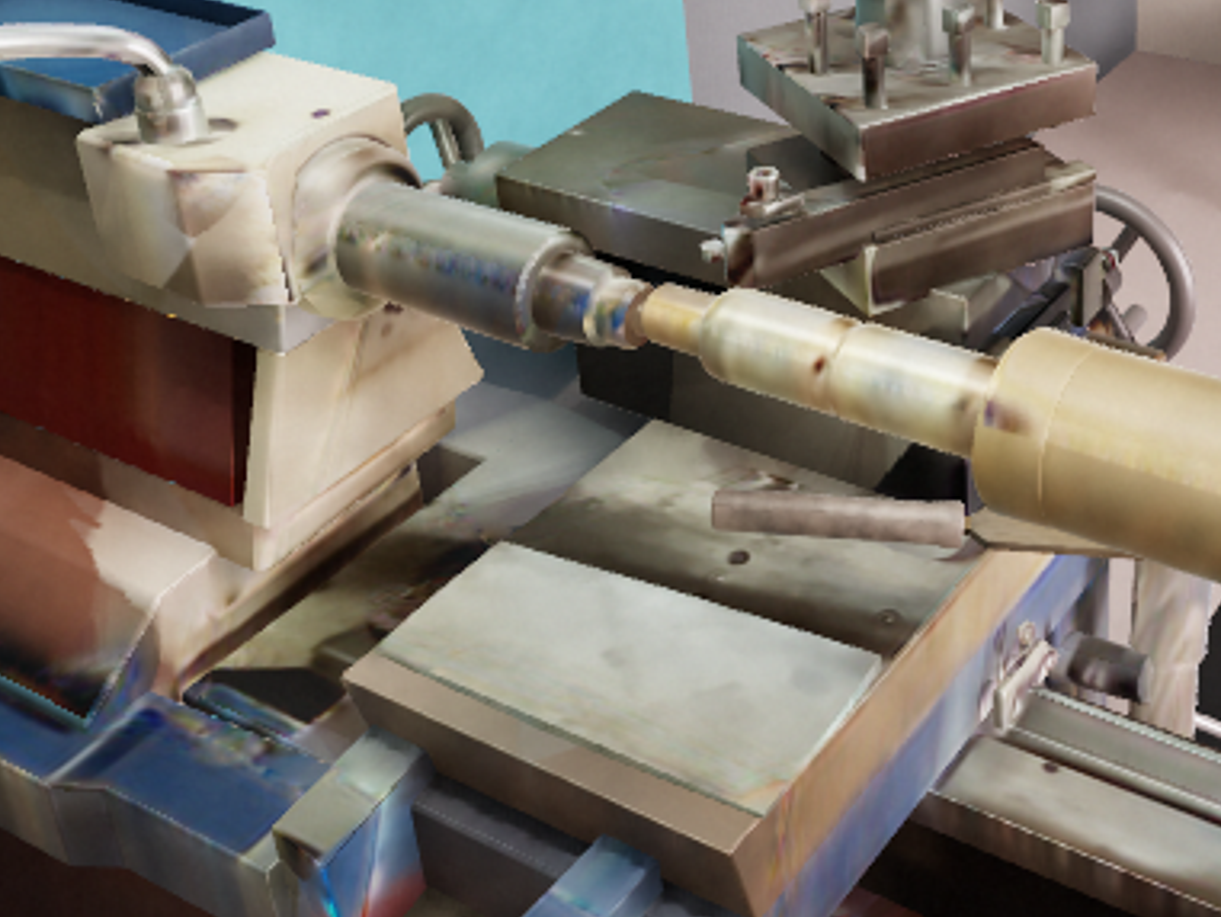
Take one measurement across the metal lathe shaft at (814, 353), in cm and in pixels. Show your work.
Real size ≈ 3.7 cm
Endpoints: (799, 406), (828, 311)
Apparent size = √((828 - 799)² + (406 - 311)²) = 99 px
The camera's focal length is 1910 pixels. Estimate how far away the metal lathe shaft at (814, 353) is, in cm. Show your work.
Depth = focal length × real size / apparent size = 1910 × 3.7 / 99 = 71.4 cm
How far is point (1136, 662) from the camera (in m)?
0.980
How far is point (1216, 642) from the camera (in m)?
1.622
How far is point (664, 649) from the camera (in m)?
0.803
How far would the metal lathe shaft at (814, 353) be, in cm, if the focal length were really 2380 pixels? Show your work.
Depth = focal length × real size / apparent size = 2380 × 3.7 / 99 = 88.9 cm
